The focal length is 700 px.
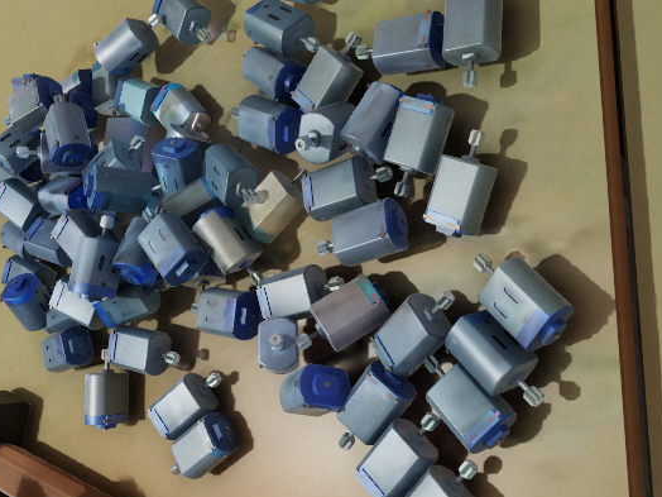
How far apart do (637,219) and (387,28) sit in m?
0.110

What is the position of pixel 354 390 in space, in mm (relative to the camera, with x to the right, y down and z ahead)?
(8, 50, 247)

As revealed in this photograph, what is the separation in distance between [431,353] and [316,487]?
0.079 meters

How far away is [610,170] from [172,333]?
0.206m

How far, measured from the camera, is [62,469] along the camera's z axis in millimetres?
366

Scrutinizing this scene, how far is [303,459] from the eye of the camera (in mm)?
278

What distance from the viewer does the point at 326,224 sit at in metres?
0.284

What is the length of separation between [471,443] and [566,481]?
0.033 metres

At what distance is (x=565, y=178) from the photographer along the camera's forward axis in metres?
0.230

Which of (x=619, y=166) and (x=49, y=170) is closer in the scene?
(x=619, y=166)

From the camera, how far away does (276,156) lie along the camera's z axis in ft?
0.997

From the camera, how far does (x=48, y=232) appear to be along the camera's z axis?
342 mm

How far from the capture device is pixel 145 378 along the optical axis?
0.336m

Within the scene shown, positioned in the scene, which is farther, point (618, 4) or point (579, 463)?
point (618, 4)

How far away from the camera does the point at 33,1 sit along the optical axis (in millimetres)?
429

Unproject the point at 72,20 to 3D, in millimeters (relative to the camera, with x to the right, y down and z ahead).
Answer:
(-146, -129, 403)

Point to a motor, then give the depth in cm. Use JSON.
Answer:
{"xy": [197, 462], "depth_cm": 29.1}

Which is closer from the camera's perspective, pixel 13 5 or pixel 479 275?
pixel 479 275
